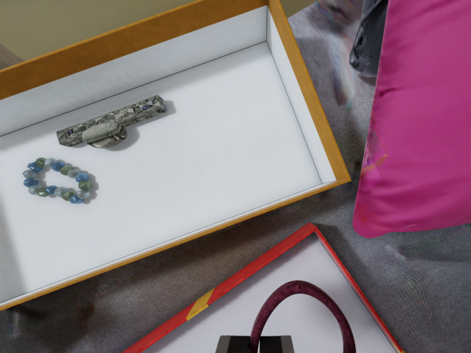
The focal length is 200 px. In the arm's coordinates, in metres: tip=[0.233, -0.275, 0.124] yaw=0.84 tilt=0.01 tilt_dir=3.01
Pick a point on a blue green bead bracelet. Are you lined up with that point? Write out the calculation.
Blue green bead bracelet: pixel (82, 183)
Where the gripper would land: (259, 266)
Gap right in the picture: about -0.179 m
Gap up in the picture: about 0.084 m
Picture right, in the arm's axes = (cos(yaw), sin(yaw)) = (cos(0.84), sin(0.84)) = (0.667, 0.745)
Picture up, in the arm's axes = (-sin(yaw), cos(yaw)) = (-0.745, 0.667)
Move = gap right * picture right + gap up * picture up = -0.179 * (0.667, 0.745) + 0.084 * (-0.745, 0.667) = (-0.182, -0.077) m
Target = tip + move = (0.233, -0.275) + (-0.182, -0.077) = (0.051, -0.352) m
Distance to move = sqrt((-0.182)^2 + (-0.077)^2) = 0.198 m
Lined up (within 0.02 m)? 0.198 >= 0.02, so no
